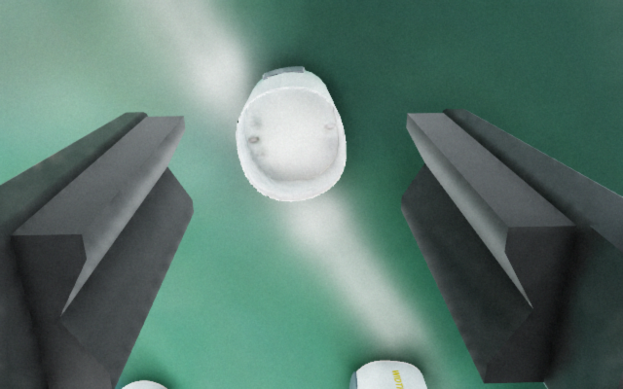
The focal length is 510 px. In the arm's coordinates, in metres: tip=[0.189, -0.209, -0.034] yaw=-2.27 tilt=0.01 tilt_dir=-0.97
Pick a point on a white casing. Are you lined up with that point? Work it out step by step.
White casing: pixel (311, 143)
Where the gripper would land: (296, 126)
Error right in the image: about 0.004 m
Error up in the image: about -0.005 m
Image right, in the arm's axes = (cos(yaw), sin(yaw)) = (cos(-2.27), sin(-2.27)) = (-0.644, -0.765)
Image up, in the arm's axes = (-sin(yaw), cos(yaw)) = (0.765, -0.644)
Move = error right * image right + error up * image up = 0.004 * (-0.644, -0.765) + (-0.005) * (0.765, -0.644) = (-0.006, 0.000) m
Goal = tip + move = (0.189, -0.209) + (-0.006, 0.000) = (0.183, -0.209) m
Length of the move = sqrt((-0.006)^2 + 0.000^2) = 0.006 m
Lined up (within 0.02 m)? 0.006 < 0.02, so yes
